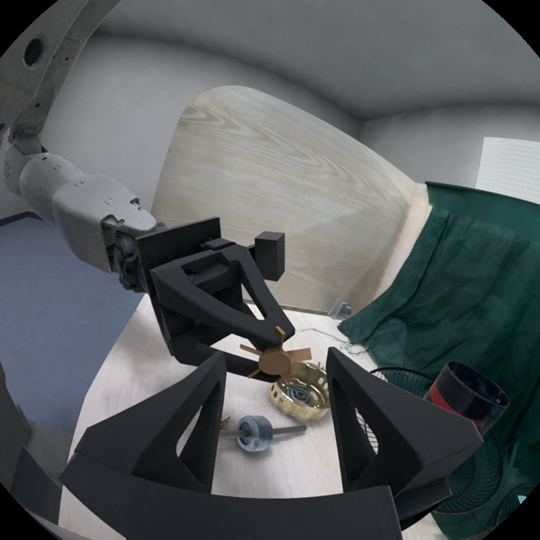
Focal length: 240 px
- So is pixel (122, 243) left of the fingers, or right of them? Answer in a sentence.
- It's left for pixel (122, 243).
- Side offset from my fingertips to pixel (147, 225) (metres)? Answer in a sentence.
- I'd say 0.133 m to the left.
- Along the approach direction, how far is the blue-grey rotor past the fingertips (metres)? Tell me briefly.
- Around 0.030 m to go.
- Operator question: how far should I jog the arm left/right and up/down to center on the blue-grey rotor (metres)? Reply in plain English.
- 0.017 m to the left and 0.123 m down in the tool frame.
